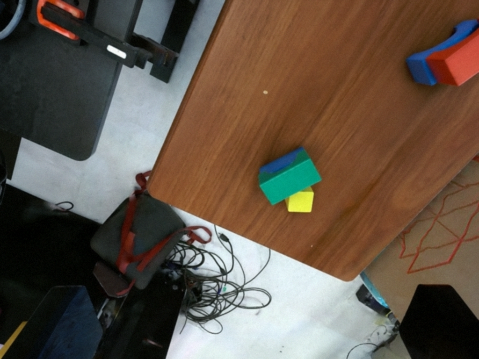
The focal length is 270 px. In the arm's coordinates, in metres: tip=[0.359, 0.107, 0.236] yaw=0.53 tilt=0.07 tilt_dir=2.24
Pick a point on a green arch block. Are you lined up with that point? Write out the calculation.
Green arch block: pixel (293, 177)
Going straight down, the gripper lands at: (244, 109)
Offset right in the picture: about 0.053 m
Offset up in the picture: about -0.059 m
Picture right, in the arm's axes = (cos(yaw), sin(yaw)) = (cos(0.53), sin(0.53)) = (0.863, 0.506)
Picture up, in the arm's axes = (-sin(yaw), cos(yaw)) = (-0.506, 0.863)
Move = offset right * picture right + offset up * picture up = 0.053 * (0.863, 0.506) + (-0.059) * (-0.506, 0.863) = (0.076, -0.024) m
New position = tip + move = (0.359, 0.107) + (0.076, -0.024) = (0.435, 0.083) m
Length of the move = sqrt(0.076^2 + (-0.024)^2) = 0.080 m
Lined up (within 0.02 m)? 0.080 >= 0.02, so no
